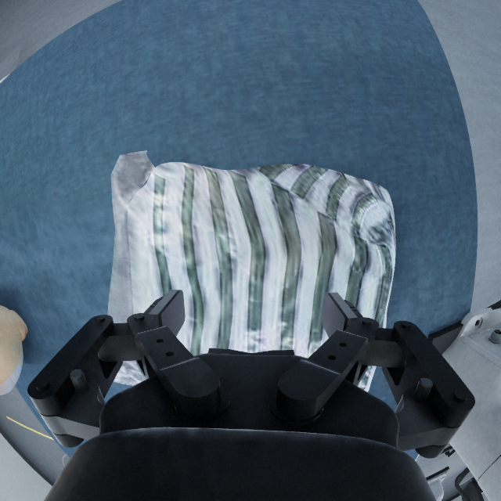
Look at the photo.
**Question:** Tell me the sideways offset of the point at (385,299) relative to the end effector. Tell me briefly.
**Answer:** About 4.0 inches right, I think.

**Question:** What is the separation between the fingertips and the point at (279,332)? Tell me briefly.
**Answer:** That's about 1.7 inches.

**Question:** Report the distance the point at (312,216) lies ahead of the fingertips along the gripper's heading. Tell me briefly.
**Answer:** Around 1.2 inches to go.

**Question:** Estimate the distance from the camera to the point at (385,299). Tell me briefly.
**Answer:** Depth: 6.5 inches.

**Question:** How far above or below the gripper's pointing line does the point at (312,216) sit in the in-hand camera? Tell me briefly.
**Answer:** Jog 2.0 inches up.

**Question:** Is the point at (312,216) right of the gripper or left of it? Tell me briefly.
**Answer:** Right for the point at (312,216).

